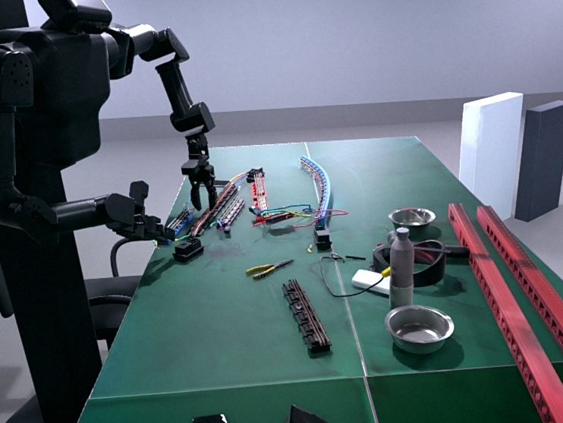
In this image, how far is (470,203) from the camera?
2139 mm

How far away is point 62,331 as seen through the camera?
1.670 m

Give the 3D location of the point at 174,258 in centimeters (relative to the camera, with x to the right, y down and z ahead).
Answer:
(-34.2, 15.0, 181.5)

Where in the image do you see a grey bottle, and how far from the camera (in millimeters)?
(397, 257), 1397 millimeters

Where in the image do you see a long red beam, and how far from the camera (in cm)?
(535, 375), 110.8 cm

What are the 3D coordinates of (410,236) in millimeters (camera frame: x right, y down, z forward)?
(436, 84, 1895)

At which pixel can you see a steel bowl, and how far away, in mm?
(407, 329), 1375 mm

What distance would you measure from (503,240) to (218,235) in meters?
0.942

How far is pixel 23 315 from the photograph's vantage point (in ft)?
5.524

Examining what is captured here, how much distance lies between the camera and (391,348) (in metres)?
1.319

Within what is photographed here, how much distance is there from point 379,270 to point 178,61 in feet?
3.173

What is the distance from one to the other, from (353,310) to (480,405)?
442 mm

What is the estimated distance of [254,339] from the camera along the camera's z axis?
1.389m

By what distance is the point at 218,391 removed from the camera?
1208mm

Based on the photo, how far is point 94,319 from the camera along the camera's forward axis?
81.41 inches

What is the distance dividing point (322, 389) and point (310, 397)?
3.6 centimetres

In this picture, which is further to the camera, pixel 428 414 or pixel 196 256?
pixel 196 256

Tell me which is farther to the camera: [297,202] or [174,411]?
[297,202]

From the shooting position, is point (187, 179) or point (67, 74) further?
point (187, 179)

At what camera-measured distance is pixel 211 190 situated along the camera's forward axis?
204.7cm
